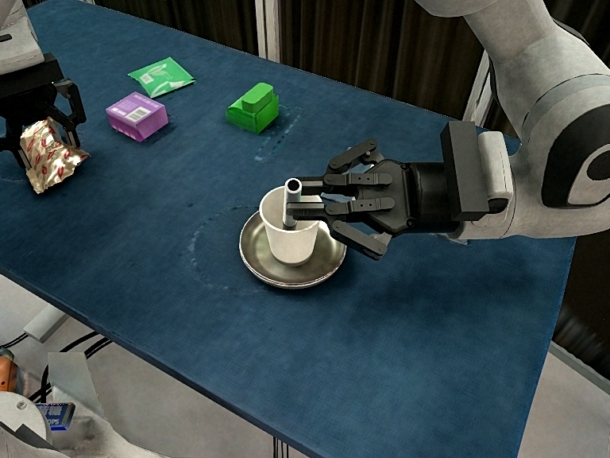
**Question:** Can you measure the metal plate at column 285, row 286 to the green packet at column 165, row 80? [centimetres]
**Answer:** Looks like 50.4 cm.

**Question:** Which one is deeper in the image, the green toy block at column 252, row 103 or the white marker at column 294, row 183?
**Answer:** The green toy block is further.

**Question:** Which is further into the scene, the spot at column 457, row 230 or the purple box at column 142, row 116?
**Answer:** The purple box at column 142, row 116, it's more distant.

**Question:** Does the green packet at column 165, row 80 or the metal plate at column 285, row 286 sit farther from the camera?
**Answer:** The green packet, it's more distant.

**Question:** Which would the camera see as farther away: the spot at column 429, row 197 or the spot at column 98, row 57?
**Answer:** The spot at column 98, row 57 is deeper.

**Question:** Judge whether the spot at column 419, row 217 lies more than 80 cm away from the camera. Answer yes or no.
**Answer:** no

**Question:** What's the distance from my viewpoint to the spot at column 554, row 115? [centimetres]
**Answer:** 42.8 cm.

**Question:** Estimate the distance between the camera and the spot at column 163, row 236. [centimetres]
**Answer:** Roughly 64.8 cm from the viewpoint.

